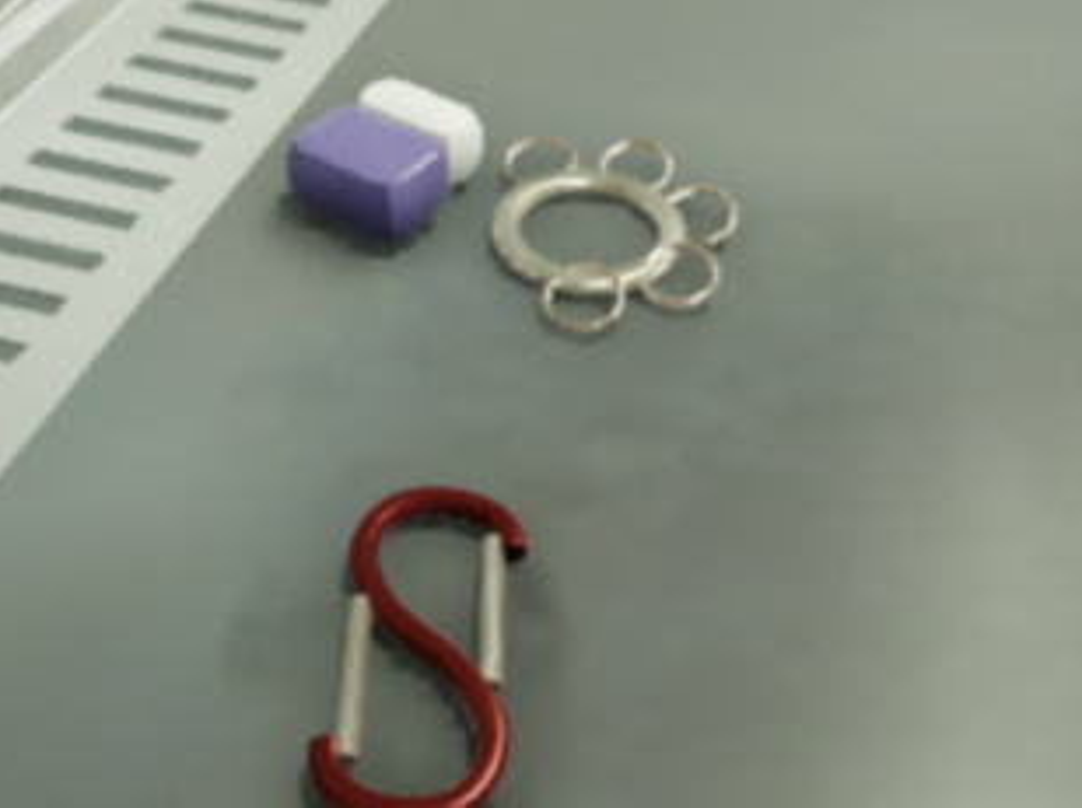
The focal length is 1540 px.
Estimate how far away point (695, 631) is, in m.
0.199
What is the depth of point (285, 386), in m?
0.225
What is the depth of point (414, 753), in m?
0.181
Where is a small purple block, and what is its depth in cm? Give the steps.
Position in the image: (397, 141)
Edge pixels: (324, 216), (442, 98)
Apparent size = √((442 - 324)² + (216 - 98)²) = 167 px
True size ≈ 2.9 cm
Depth = focal length × true size / apparent size = 1540 × 2.9 / 167 = 26.7 cm
